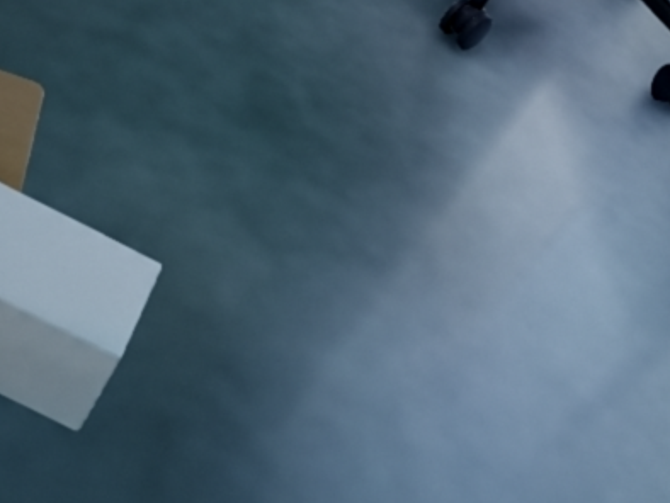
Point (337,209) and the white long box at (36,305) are 3ft apart.
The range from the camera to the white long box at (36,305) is 1ft.
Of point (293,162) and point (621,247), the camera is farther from point (621,247).
